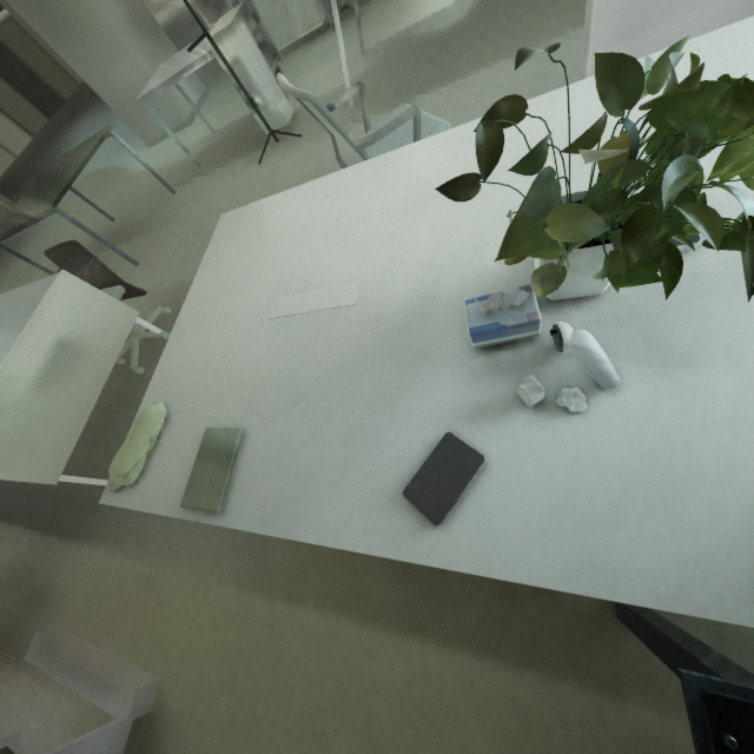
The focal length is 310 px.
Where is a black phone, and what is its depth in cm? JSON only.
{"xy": [436, 487], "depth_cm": 54.5}
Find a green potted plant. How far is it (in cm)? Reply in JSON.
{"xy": [579, 231], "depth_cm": 36.7}
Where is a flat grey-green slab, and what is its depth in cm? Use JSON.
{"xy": [217, 461], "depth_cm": 76.8}
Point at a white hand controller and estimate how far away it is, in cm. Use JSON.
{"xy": [576, 344], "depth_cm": 51.4}
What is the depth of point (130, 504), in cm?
84.5
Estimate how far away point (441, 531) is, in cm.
52.6
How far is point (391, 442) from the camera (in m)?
0.624
